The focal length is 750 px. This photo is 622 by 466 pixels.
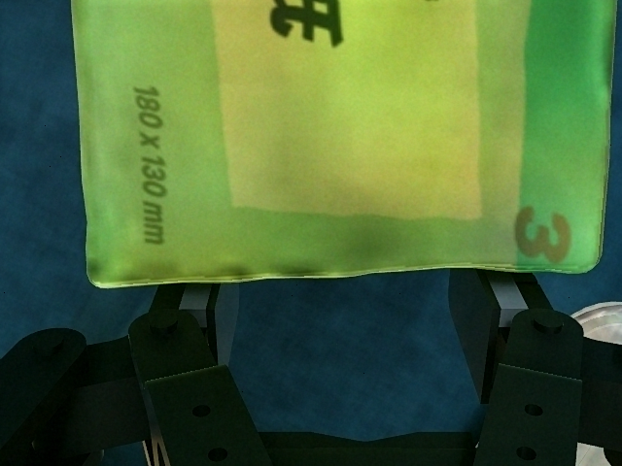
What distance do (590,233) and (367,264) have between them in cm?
4.0

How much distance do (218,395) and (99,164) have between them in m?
0.048

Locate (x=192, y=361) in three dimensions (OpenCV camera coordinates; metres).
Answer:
(-0.019, 0.021, 0.121)

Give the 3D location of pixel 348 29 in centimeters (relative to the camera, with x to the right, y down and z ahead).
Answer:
(0.6, -3.4, 12.7)

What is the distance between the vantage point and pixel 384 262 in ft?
0.445

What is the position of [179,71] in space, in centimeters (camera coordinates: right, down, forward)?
(-2.2, -2.8, 12.7)

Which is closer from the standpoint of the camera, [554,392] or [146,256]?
[554,392]

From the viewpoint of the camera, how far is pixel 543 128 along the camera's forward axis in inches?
5.14

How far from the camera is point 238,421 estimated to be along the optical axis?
100mm

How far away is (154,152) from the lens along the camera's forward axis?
13.0 cm

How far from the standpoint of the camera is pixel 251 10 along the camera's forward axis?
0.125m

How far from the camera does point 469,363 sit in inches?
6.14

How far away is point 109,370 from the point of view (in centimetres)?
12.7

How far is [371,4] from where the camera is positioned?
4.96 inches

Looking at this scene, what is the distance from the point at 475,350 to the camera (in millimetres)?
151

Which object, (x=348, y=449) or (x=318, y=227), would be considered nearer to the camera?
(x=348, y=449)

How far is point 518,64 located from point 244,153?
5.0 cm

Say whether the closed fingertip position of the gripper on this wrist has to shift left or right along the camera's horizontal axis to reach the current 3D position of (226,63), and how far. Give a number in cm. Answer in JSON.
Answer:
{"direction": "left", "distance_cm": 2.2}

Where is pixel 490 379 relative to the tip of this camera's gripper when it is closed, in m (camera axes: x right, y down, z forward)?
(0.027, 0.019, -0.027)

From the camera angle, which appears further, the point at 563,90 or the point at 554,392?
the point at 563,90

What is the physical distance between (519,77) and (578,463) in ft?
0.626

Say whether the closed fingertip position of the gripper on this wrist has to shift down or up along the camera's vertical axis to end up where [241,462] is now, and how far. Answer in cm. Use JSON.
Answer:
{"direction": "down", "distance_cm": 2.0}

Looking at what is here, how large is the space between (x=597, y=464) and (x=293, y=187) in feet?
0.659

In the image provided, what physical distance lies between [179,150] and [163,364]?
37mm

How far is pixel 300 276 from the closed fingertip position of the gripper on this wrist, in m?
0.037
